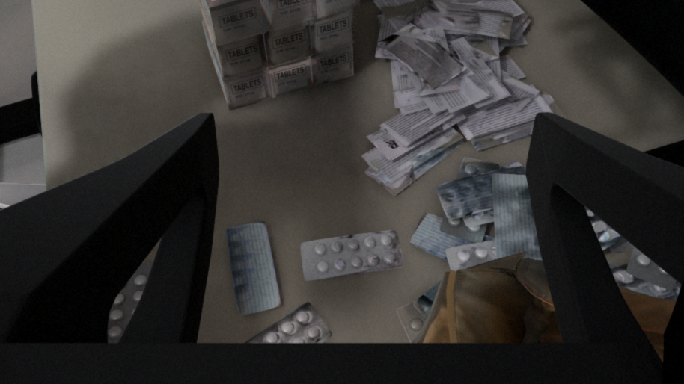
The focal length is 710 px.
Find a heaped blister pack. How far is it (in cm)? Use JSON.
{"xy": [450, 193], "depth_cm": 58.1}
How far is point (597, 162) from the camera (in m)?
0.103
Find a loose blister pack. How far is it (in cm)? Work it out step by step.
Position in the image: (345, 257)
Endpoints: (301, 261), (400, 247)
Size in the image = √((400 − 301)² + (261 − 247)²) = 100 px
True size ≈ 7.9 cm
Depth = focal length × true size / size in the image = 710 × 7.9 / 100 = 56.1 cm
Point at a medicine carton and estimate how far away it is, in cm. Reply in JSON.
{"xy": [245, 21], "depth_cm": 59.3}
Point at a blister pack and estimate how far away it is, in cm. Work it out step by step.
Position in the image: (250, 267)
Endpoints: (232, 271), (273, 263)
Size in the image = √((273 − 232)² + (271 − 263)²) = 42 px
True size ≈ 3.3 cm
Depth = focal length × true size / size in the image = 710 × 3.3 / 42 = 55.8 cm
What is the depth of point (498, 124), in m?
0.638
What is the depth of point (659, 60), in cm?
56.3
